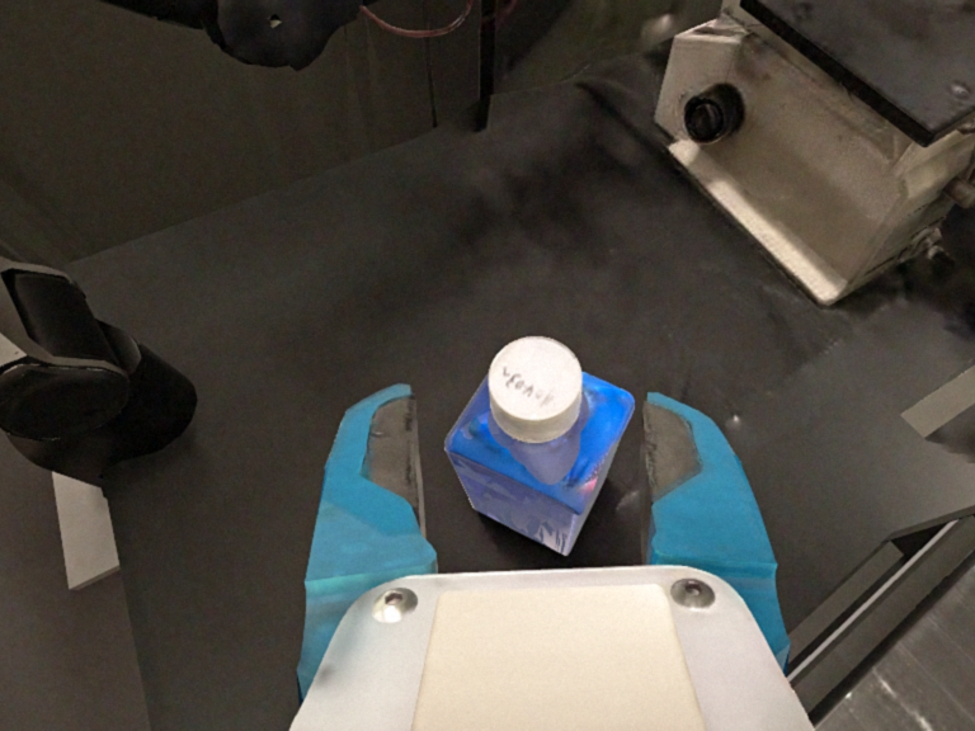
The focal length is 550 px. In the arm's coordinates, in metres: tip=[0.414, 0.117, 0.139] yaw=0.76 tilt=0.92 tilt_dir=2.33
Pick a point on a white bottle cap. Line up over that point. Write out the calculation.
White bottle cap: pixel (552, 377)
Spot straight below the gripper: (534, 464)
Error right in the picture ≈ 0.007 m
Error up in the picture ≈ 0.025 m
Picture right, in the arm's axes = (cos(yaw), sin(yaw)) = (cos(0.76), sin(0.76)) = (0.725, 0.689)
Picture up, in the arm's axes = (-sin(yaw), cos(yaw)) = (-0.689, 0.725)
Move = error right · picture right + error up · picture up = 0.007 · (0.725, 0.689) + 0.025 · (-0.689, 0.725) = (-0.012, 0.023) m
Target = tip + move = (0.414, 0.117) + (-0.012, 0.023) = (0.402, 0.140) m
Length of the move = √((-0.012)² + 0.023²) = 0.026 m
Lined up to begin with (within 0.02 m)? 0.026 ≥ 0.02, so no
